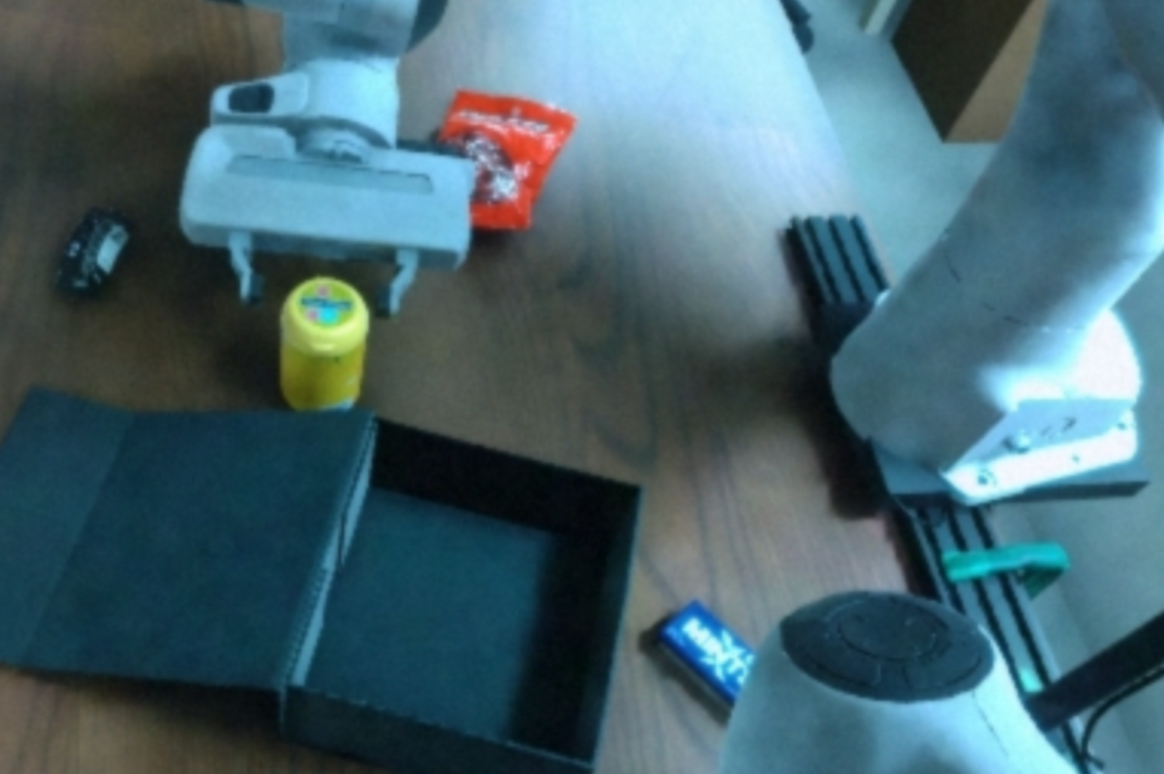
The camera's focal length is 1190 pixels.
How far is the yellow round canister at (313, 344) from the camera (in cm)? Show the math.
Actual size ≈ 5.4 cm
Opposite edges: (284, 344), (364, 344)
Size in pixels = 364 − 284 = 80 px
Distance = focal length × actual size / size in pixels = 1190 × 5.4 / 80 = 80.3 cm
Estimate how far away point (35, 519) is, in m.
0.780
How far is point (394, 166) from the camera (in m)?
0.833
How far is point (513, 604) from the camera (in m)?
0.789
